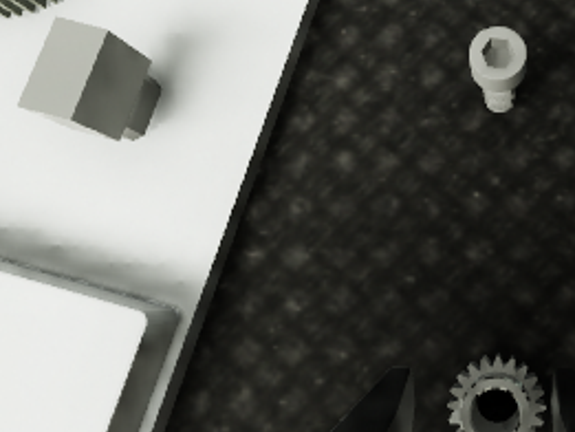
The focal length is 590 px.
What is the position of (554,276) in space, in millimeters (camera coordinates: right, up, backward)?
(66, -16, -137)

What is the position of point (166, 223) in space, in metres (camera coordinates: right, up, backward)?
(-0.025, -0.002, -0.168)

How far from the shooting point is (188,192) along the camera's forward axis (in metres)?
0.167

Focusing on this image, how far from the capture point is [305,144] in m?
0.166

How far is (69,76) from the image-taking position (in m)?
0.151

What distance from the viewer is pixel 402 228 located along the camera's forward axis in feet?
0.502

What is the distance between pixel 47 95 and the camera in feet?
0.498

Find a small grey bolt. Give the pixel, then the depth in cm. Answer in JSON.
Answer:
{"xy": [503, 60], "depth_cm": 12.6}

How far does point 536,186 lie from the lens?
14.2 centimetres

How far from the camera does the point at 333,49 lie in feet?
0.551

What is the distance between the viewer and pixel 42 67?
15.3 centimetres
